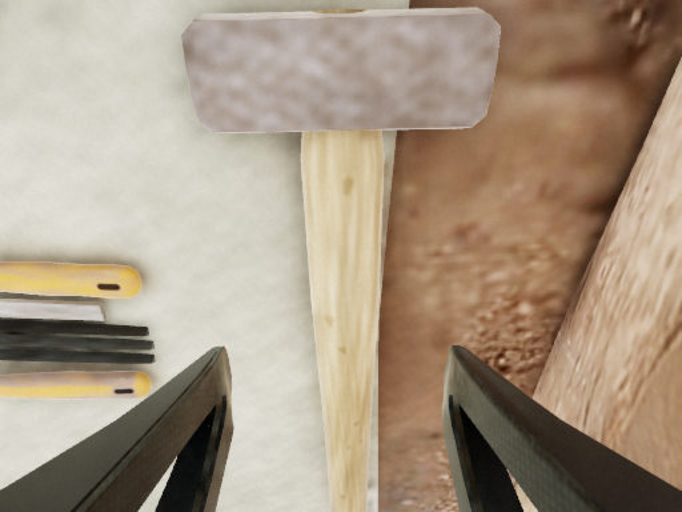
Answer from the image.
1. How far would I have to move to get from the spot at pixel 285,422 to the hammer at 444,50 in a straight line in m? Reply in plain English.
Best guess: 0.226 m.
2. Between the flat grey strip at 65,307 and the spot at pixel 16,418, which is at greater depth? Reply in plain English.
That would be the spot at pixel 16,418.
3. How far off is the spot at pixel 244,400 from the orange handled file at 39,280 in m? Reply in plain English.
About 0.129 m.
4. what is distance of the thin black file at 41,326 to the camera
Use m. Reply in plain English.
That's 0.199 m.
5. How far away does the orange handled file at 39,280 sit from the point where this was shot in m? Reply in plain English.
Depth: 0.177 m.
